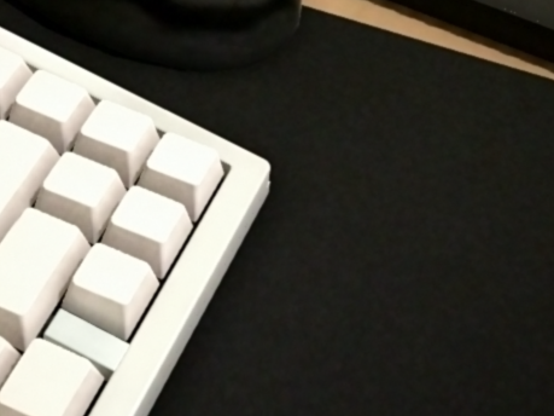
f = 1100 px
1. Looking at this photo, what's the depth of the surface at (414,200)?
Around 0.315 m
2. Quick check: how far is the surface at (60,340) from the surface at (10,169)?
Around 0.045 m
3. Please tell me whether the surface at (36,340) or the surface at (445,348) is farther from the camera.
The surface at (445,348)
